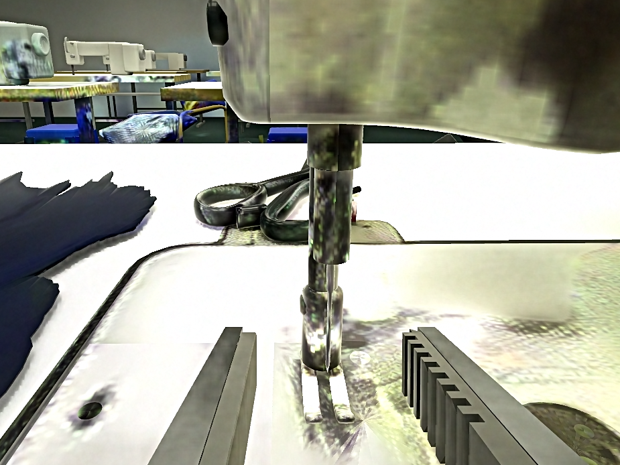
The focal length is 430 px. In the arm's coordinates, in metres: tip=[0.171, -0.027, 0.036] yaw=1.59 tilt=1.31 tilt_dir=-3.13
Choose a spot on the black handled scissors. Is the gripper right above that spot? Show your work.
Black handled scissors: at (275, 228)
Where the gripper would land: (328, 430)
Gap right in the picture ~ -0.014 m
Gap up in the picture ~ 0.100 m
Picture right, in the arm's axes = (cos(yaw), sin(yaw)) = (cos(1.59), sin(1.59)) = (-0.019, 1.000)
Picture up, in the arm's axes = (-sin(yaw), cos(yaw)) = (-1.000, -0.019)
Move = gap right * picture right + gap up * picture up = -0.014 * (-0.019, 1.000) + 0.100 * (-1.000, -0.019) = (-0.100, -0.016) m
Target = tip + move = (0.171, -0.027) + (-0.100, -0.016) = (0.071, -0.043) m
Distance to move = sqrt((-0.100)**2 + (-0.016)**2) = 0.101 m
Lined up (within 0.02 m)? 0.101 >= 0.02, so no
